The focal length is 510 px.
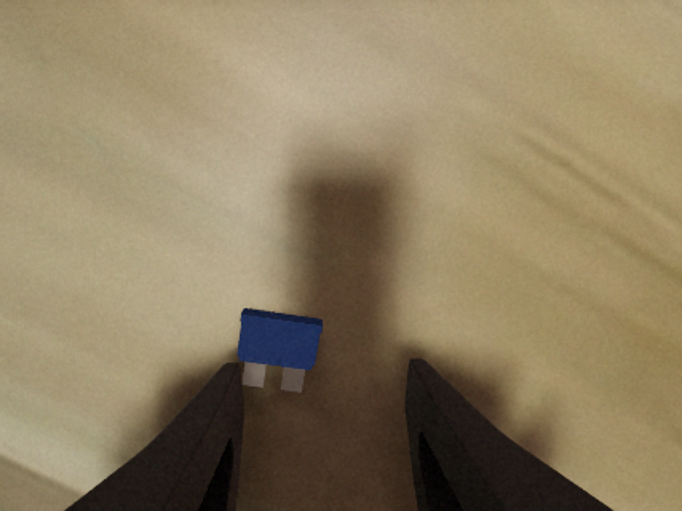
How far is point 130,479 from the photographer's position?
64mm

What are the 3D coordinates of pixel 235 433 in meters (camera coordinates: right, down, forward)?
(-0.020, 0.035, 0.100)

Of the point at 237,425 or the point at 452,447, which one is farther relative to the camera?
the point at 237,425

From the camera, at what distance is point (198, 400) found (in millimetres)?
87

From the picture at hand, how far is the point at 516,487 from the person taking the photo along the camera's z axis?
2.42 inches

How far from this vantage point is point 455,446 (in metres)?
0.074

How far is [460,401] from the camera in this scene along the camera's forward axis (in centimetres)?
8.5

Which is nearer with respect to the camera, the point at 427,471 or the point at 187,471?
the point at 187,471

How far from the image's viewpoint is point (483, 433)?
75 mm

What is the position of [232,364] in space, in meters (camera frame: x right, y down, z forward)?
(-0.022, 0.022, 0.102)

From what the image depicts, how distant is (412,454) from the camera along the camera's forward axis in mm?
104

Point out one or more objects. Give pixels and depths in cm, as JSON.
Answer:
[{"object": "blue blade fuse", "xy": [296, 347], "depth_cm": 11.6}]

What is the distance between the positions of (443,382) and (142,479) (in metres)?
0.052

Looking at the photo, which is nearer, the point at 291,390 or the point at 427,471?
the point at 427,471

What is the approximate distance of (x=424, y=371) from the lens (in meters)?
0.098

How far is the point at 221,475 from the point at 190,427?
0.87 inches
